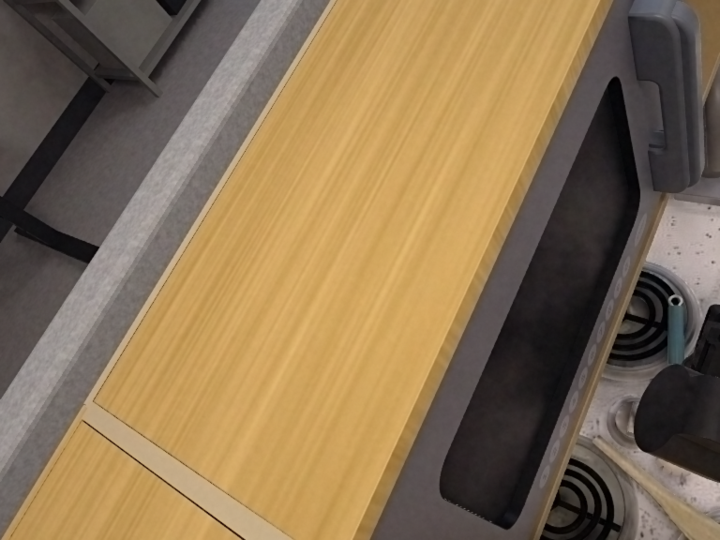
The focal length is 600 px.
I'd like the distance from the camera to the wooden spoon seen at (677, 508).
about 0.522 m
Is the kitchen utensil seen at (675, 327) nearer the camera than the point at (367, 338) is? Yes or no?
no
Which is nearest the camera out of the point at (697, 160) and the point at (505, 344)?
the point at (505, 344)
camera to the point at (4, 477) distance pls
about 0.349 m
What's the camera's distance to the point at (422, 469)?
about 0.228 m
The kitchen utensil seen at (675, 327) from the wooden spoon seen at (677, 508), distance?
about 0.166 m
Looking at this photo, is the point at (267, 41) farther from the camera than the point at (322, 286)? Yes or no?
yes
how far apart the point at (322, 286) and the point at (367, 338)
about 0.035 m
